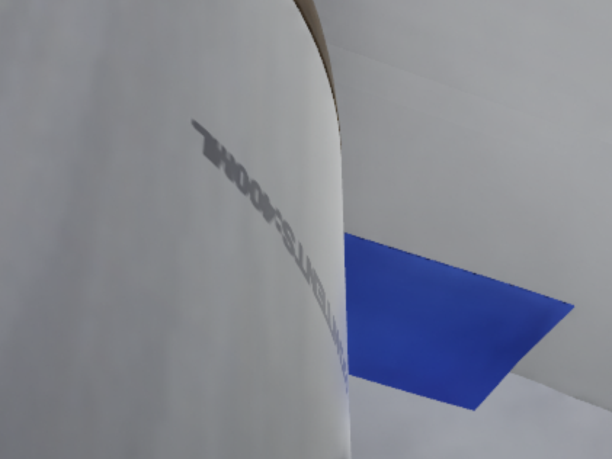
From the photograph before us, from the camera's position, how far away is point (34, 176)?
0.320 feet

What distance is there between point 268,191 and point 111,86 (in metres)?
0.02

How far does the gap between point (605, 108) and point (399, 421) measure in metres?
0.06

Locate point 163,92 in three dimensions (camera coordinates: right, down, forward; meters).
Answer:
(-0.011, -0.010, 0.114)

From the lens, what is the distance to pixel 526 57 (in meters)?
0.20

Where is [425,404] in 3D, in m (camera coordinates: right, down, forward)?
(0.018, 0.027, 0.240)

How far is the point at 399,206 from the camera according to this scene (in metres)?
0.22

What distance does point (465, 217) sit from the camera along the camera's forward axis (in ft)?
0.72

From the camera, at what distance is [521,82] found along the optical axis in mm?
207

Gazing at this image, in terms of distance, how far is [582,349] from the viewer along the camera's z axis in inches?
9.24

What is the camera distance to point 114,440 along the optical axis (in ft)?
0.28

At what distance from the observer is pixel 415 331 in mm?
232

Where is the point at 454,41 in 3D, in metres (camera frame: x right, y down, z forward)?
(0.019, -0.025, 0.204)

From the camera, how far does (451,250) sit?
22.4cm

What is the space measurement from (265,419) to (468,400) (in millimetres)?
141
